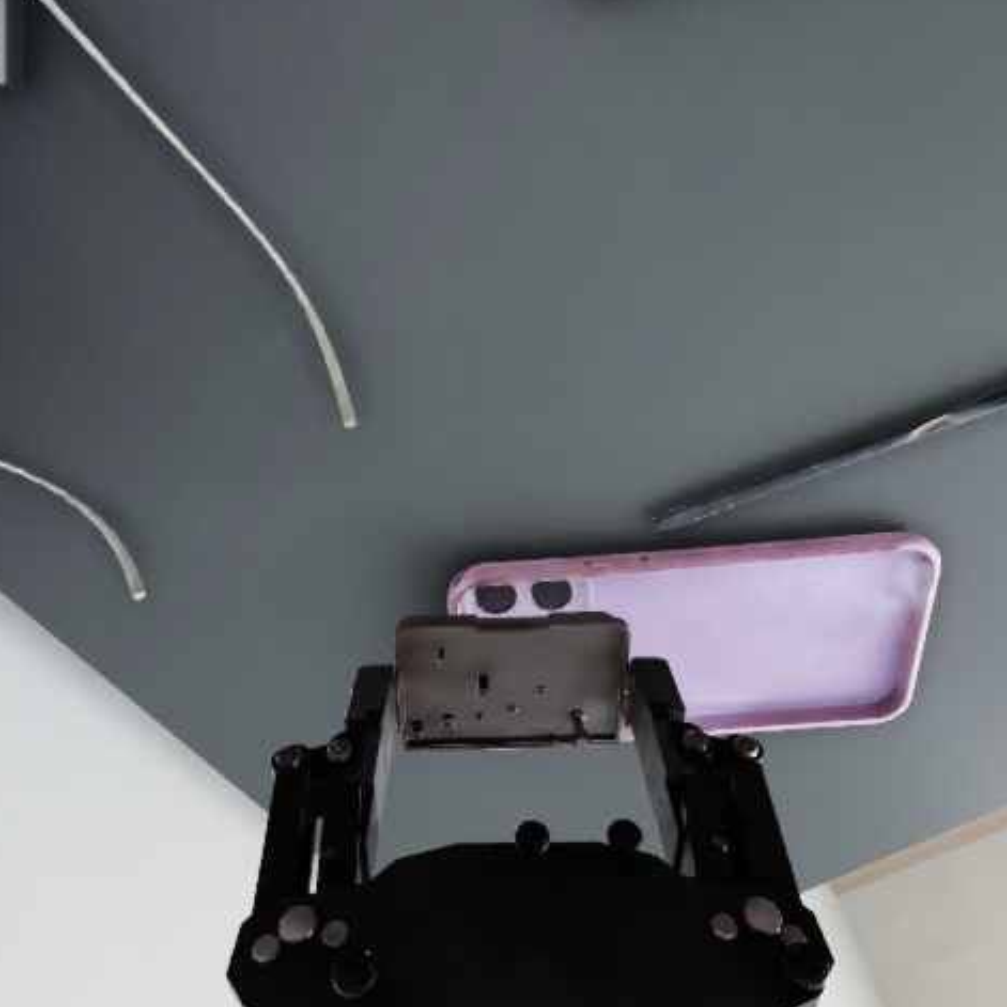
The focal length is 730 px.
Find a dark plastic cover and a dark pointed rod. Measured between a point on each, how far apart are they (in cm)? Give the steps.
Dark plastic cover: at (494, 672), depth ~ 17.6 cm
Dark pointed rod: at (834, 458), depth ~ 22.2 cm
Offset across the image ~ 11.6 cm
Depth offset = 22.2 - 17.6 = 4.6 cm
Distance = sqrt(offset across the image**2 + depth offset**2) = sqrt(11.6**2 + 4.6**2) = 12.5 cm
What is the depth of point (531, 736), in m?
0.185
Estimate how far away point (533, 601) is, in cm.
24.7
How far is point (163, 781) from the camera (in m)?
0.284
